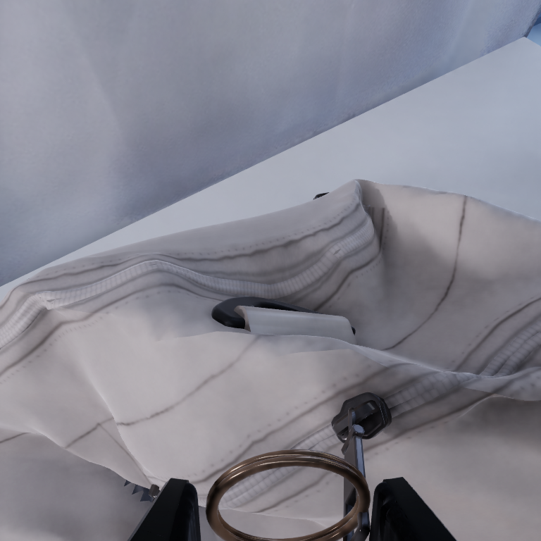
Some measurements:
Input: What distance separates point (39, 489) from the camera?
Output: 17.0 centimetres
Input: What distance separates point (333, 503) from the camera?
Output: 11.5 centimetres
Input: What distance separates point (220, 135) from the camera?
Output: 39.8 centimetres
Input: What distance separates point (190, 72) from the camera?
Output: 32.8 centimetres
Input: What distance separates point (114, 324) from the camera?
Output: 11.6 centimetres
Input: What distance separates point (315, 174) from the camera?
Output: 39.2 centimetres
